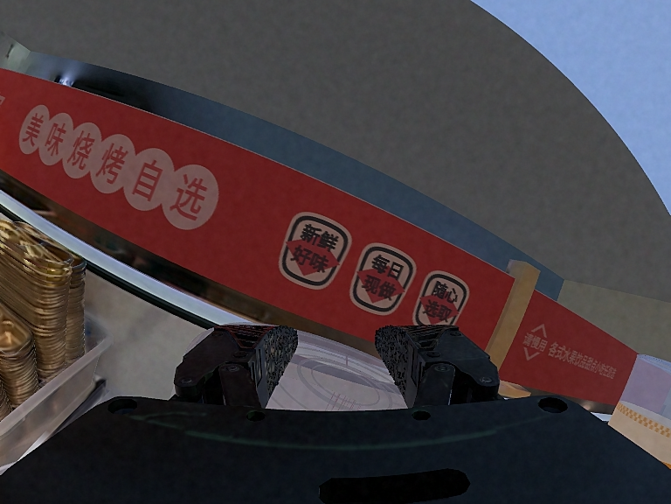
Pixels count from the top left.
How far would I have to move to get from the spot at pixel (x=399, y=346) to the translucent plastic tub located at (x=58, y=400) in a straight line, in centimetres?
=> 51.2
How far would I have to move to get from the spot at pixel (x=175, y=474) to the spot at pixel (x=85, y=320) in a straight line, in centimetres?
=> 62.7
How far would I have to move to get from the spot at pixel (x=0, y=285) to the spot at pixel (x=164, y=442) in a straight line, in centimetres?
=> 50.5
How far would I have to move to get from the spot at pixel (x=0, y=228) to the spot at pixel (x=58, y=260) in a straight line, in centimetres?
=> 14.7
